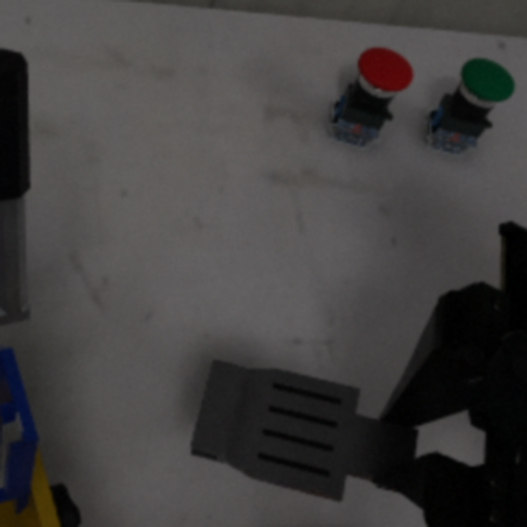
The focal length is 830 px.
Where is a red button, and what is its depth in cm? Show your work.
Location: (391, 76)
Edges: (344, 143), (394, 52)
Size in the image = √((394 − 344)² + (143 − 52)²) = 104 px
True size ≈ 8.0 cm
Distance from the camera = focal length × true size / size in the image = 830 × 8.0 / 104 = 63.8 cm
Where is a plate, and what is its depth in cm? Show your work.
Location: (313, 454)
Edges: (292, 489), (321, 379)
Size in the image = √((321 − 292)² + (489 − 379)²) = 114 px
True size ≈ 5.6 cm
Distance from the camera = focal length × true size / size in the image = 830 × 5.6 / 114 = 40.8 cm
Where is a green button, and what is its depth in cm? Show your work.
Location: (484, 85)
Edges: (437, 151), (496, 63)
Size in the image = √((496 − 437)² + (151 − 63)²) = 106 px
True size ≈ 8.2 cm
Distance from the camera = focal length × true size / size in the image = 830 × 8.2 / 106 = 64.2 cm
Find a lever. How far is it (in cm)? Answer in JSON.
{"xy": [1, 135], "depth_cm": 29.9}
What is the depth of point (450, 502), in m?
0.310
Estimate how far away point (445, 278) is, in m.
0.590
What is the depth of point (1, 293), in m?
0.349
